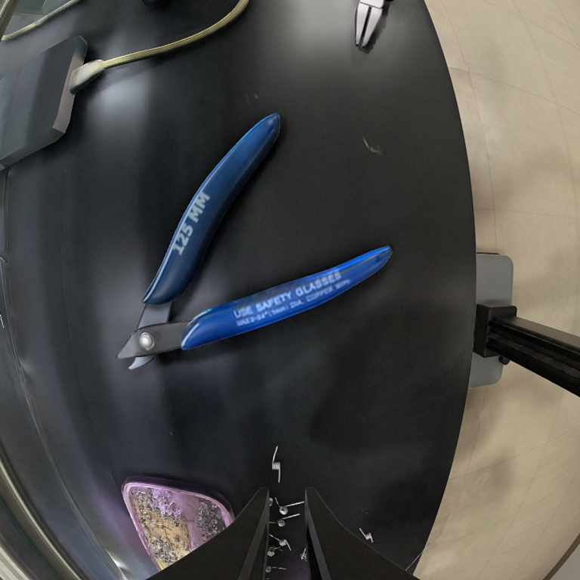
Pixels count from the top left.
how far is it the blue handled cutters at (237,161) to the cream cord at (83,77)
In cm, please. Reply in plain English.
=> Going straight from the blue handled cutters at (237,161) to the cream cord at (83,77) covers 10.8 cm.
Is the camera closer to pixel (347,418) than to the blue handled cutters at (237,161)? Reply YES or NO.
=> NO
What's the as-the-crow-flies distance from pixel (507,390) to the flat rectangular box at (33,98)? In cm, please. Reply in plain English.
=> Measured in 3D, the distance from pixel (507,390) to the flat rectangular box at (33,98) is 161.0 cm.
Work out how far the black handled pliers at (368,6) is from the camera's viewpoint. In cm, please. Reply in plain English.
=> The camera is separated from the black handled pliers at (368,6) by 9.8 cm.
